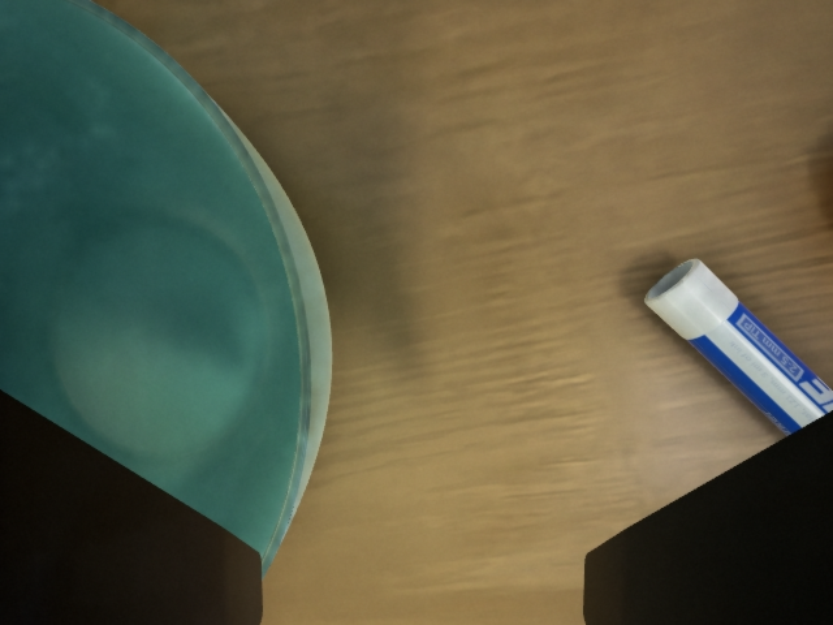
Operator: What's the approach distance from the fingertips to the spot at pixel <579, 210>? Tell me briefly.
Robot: 7.3 centimeters more.
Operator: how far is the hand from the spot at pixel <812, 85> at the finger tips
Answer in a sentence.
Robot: It measures 16.9 centimeters.
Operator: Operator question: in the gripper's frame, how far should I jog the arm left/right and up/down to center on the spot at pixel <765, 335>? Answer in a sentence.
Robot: It's 9.3 centimeters to the right and 3.5 centimeters up in the gripper's frame.
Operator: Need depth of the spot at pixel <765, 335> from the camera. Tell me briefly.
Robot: Approximately 12.3 centimeters.
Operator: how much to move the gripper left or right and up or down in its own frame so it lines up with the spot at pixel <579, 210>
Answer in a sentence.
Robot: In the tool frame, pointing the fingers straight at the spot at pixel <579, 210> calls for a shift of 5.0 centimeters to the right and 7.2 centimeters up.
